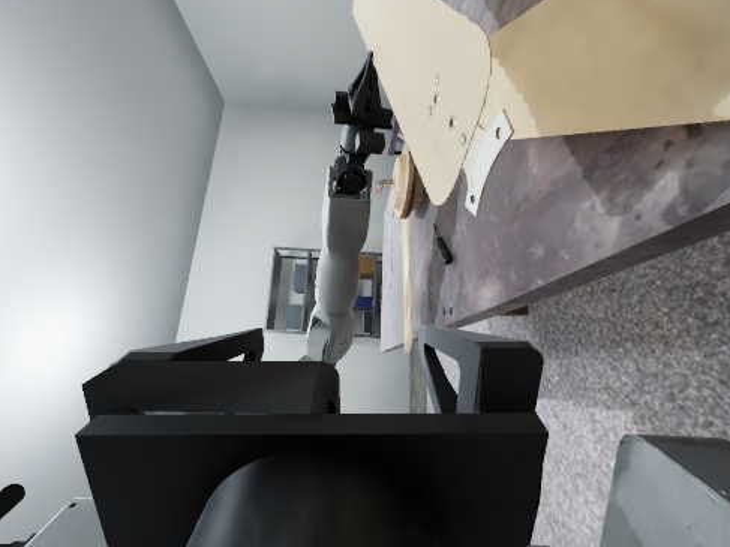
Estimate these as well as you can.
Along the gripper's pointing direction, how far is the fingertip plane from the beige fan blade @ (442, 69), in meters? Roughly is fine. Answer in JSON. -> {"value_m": 0.12}
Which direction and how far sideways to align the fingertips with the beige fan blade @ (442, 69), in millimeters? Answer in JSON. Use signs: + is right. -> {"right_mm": 78}
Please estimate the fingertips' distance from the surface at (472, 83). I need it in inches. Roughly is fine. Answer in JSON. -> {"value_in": 7}
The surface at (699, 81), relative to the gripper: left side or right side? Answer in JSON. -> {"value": "right"}
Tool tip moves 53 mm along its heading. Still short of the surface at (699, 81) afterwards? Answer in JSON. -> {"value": false}
